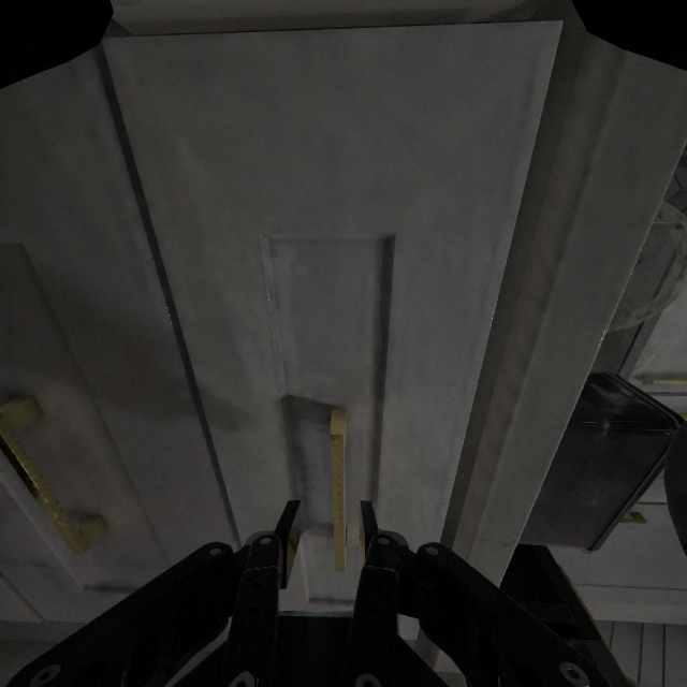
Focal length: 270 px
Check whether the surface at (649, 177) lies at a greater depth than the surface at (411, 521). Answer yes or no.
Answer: No.
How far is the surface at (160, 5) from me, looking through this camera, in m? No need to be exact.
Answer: 0.11 metres.
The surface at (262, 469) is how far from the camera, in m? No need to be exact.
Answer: 0.21 metres.
